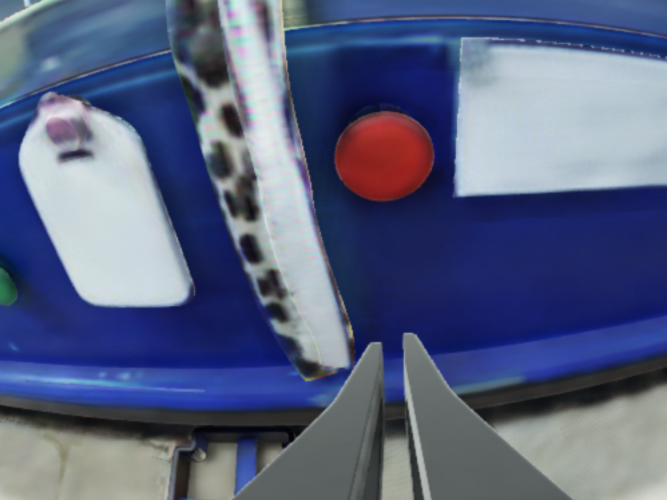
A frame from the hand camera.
To reach the white hanging tag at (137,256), the hand has to go left.
Aligning the claw with the white paper notice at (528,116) in the gripper's frame takes 51 millimeters right and 51 millimeters up.
Your fingertips get to the spot at (559,126) if you move the hand 65 millimeters right, 48 millimeters up and 68 millimeters forward.
In camera coordinates, the white paper notice has a depth of 145 millimeters.
Relative to the jaws, the side-to-side position of the spot at (525,264) is 68 millimeters right.
Only counting the approach direction, the white hanging tag is forward of the fingertip plane by 57 millimeters.
